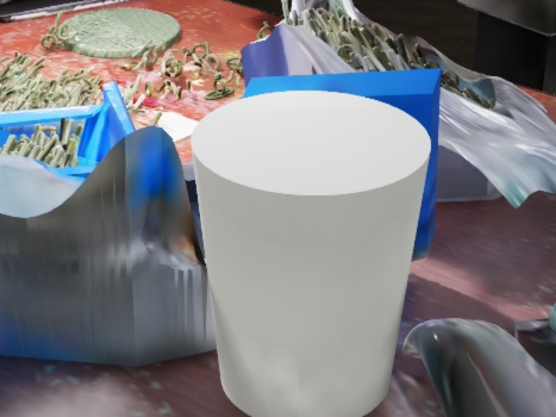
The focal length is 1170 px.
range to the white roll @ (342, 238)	21.0 inches
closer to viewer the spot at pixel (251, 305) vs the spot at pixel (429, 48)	the spot at pixel (251, 305)
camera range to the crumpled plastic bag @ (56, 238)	23.6 inches
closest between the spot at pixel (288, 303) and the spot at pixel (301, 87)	the spot at pixel (288, 303)
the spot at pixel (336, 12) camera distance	33.8 inches
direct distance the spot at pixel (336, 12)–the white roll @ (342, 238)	14.3 inches
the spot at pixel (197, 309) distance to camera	25.1 inches
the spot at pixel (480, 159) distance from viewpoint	28.4 inches
